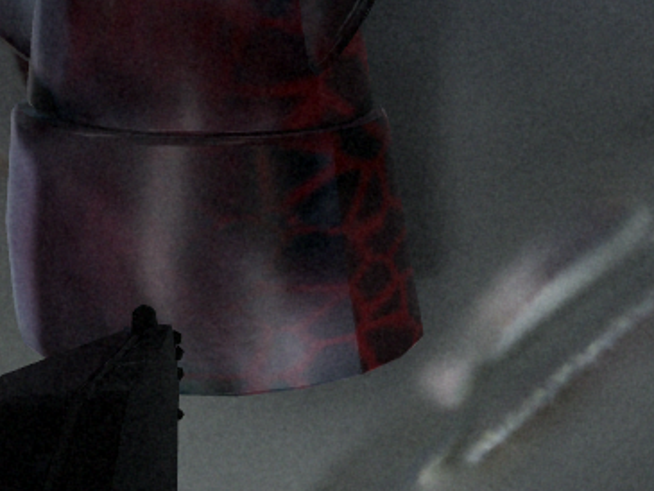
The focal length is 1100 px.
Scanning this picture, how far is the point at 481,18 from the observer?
169 mm

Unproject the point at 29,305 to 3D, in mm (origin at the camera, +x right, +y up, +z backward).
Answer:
(-42, -9, -154)

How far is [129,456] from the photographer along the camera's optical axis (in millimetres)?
74

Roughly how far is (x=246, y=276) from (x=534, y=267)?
0.185ft

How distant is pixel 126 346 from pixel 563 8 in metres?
0.099

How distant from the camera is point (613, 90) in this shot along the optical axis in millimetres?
167

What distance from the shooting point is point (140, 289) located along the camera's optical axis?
141 millimetres

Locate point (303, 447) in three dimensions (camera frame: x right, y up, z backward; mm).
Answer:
(-4, -36, -194)

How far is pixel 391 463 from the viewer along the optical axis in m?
0.191

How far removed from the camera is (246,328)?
14.4cm

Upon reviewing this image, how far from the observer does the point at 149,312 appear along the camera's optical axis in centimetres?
10.3

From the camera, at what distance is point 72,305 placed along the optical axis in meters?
0.147

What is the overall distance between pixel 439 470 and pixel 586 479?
0.080ft

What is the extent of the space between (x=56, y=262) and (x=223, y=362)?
2.6 centimetres

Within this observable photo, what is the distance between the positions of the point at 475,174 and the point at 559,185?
0.043 ft

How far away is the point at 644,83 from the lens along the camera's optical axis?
0.544 feet

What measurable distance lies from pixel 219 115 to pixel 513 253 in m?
0.063

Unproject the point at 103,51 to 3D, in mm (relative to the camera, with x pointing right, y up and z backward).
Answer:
(-28, 24, -135)
